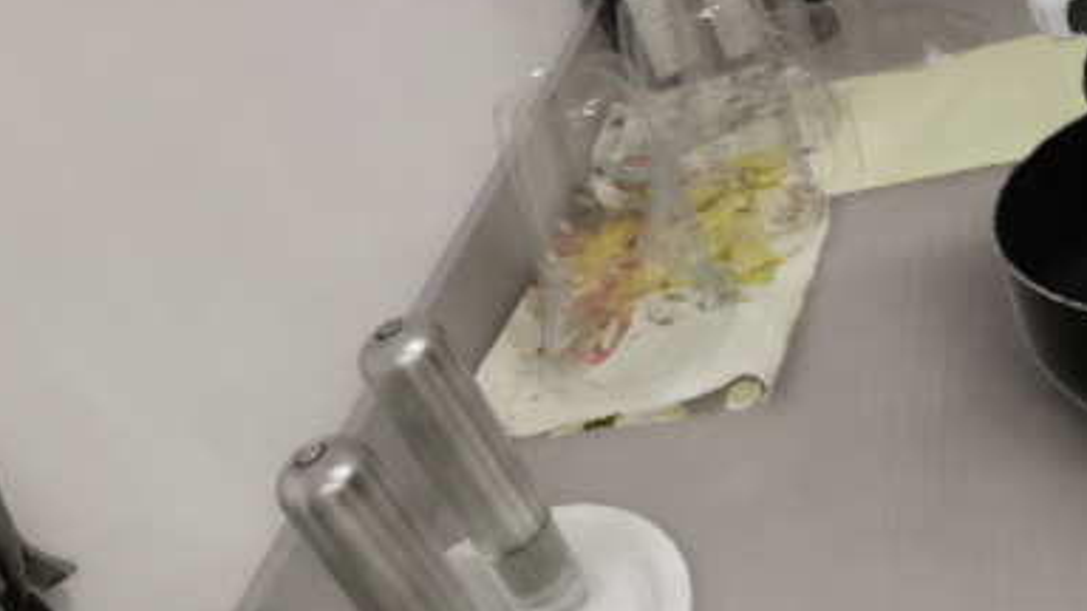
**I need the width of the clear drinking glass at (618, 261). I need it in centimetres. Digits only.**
16.5

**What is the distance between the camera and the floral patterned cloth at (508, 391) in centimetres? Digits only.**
96.1

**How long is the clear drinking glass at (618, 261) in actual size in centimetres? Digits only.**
23.2

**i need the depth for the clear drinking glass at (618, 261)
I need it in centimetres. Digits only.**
86.2

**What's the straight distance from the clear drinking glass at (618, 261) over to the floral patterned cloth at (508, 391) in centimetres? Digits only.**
16.3

